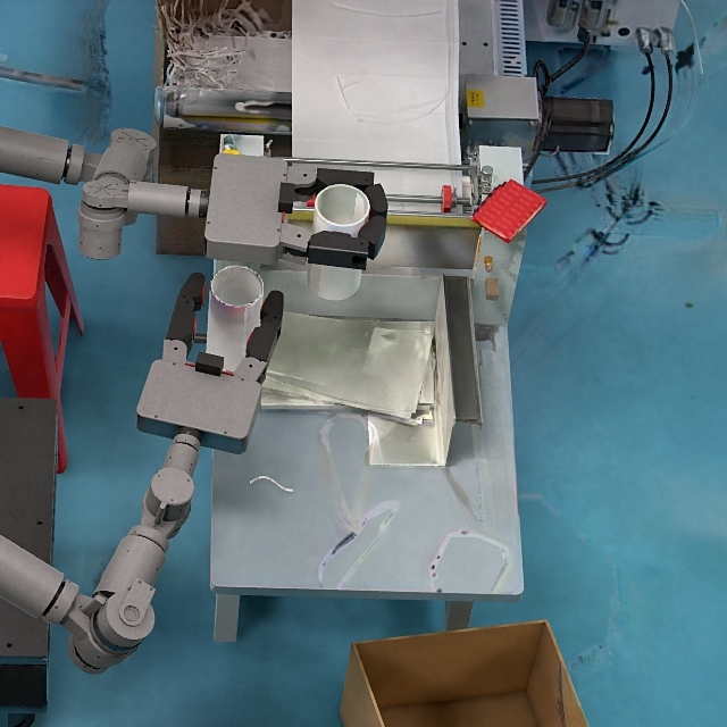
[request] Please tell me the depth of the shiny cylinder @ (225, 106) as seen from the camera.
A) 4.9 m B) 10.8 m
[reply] A
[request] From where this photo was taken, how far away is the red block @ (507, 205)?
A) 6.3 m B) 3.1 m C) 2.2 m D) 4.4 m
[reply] D
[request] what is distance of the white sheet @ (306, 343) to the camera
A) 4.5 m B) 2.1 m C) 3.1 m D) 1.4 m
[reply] A
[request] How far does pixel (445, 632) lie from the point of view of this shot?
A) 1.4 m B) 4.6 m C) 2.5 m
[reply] B
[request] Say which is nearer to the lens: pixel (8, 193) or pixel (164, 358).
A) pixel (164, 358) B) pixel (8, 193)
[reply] A
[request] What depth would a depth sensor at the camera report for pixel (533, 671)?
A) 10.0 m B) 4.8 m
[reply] B
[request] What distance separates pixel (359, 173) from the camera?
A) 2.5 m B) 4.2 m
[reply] B
